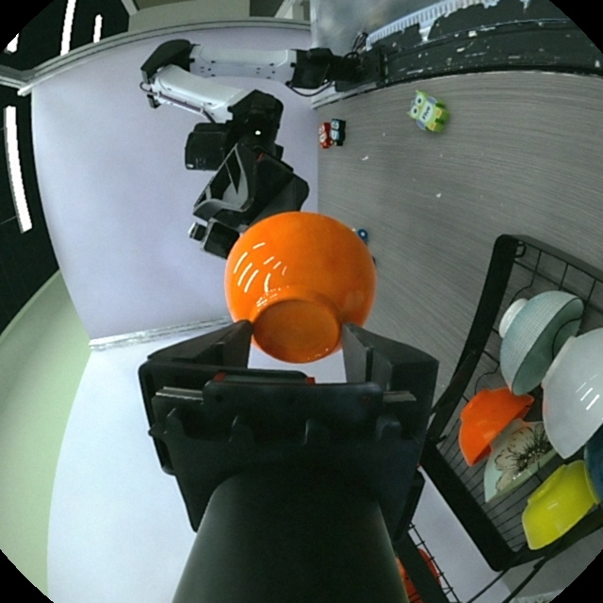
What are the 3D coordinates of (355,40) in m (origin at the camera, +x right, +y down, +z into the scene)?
(0.122, -0.588, 0.395)

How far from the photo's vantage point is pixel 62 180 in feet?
1.807

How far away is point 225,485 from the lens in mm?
62

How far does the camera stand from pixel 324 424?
64 mm

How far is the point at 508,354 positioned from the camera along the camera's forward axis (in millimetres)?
181

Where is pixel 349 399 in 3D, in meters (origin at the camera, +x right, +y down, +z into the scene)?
(0.013, 0.026, 0.068)

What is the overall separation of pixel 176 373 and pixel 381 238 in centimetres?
52.5

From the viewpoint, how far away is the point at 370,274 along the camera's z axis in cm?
17.7

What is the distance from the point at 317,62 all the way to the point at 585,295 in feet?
1.773

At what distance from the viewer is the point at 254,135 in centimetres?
30.8

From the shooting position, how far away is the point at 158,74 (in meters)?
0.284

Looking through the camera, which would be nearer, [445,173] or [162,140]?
[445,173]

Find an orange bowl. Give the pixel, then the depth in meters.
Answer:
[476,435], 0.219 meters

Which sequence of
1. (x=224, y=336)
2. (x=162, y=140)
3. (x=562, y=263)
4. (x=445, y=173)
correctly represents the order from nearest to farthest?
1. (x=224, y=336)
2. (x=562, y=263)
3. (x=445, y=173)
4. (x=162, y=140)

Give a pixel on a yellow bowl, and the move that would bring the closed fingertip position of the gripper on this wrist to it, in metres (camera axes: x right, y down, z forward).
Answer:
(530, 501), offset (0.241, 0.183, -0.016)

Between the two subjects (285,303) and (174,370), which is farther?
(285,303)

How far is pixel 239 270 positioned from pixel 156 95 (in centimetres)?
41.0

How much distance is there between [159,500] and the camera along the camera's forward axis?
0.425m

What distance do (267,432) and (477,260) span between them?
36.1 cm
